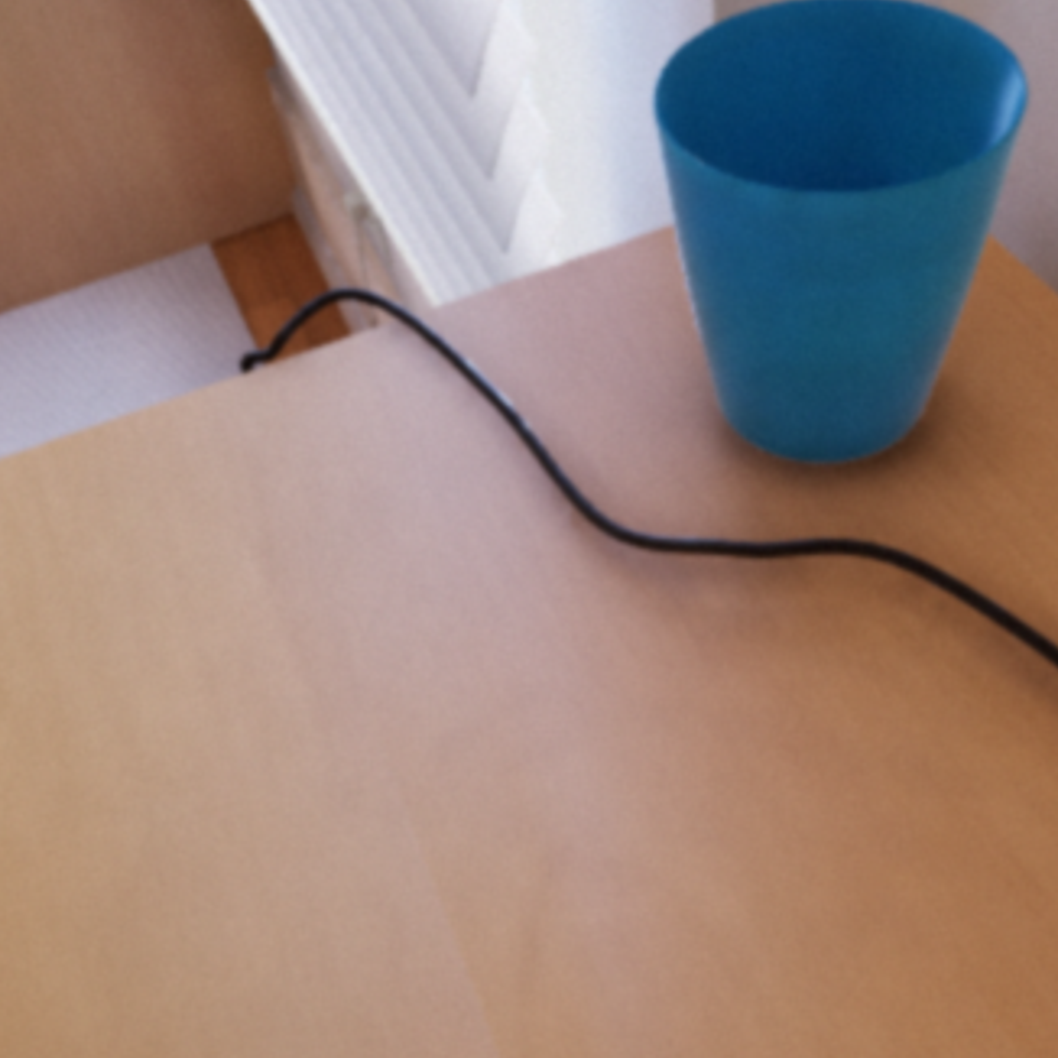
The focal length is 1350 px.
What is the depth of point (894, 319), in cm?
28.4
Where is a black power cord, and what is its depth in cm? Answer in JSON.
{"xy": [1030, 640], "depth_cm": 27.0}
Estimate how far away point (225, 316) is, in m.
1.658
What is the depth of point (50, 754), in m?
0.294
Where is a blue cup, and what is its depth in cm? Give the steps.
Position in the image: (861, 296)
Endpoints: (665, 174), (976, 267)
Size in pixels = √((976 - 665)² + (267 - 174)²) = 325 px
Physical size ≈ 6.8 cm
Depth = focal length × physical size / size in pixels = 1350 × 6.8 / 325 = 28.2 cm
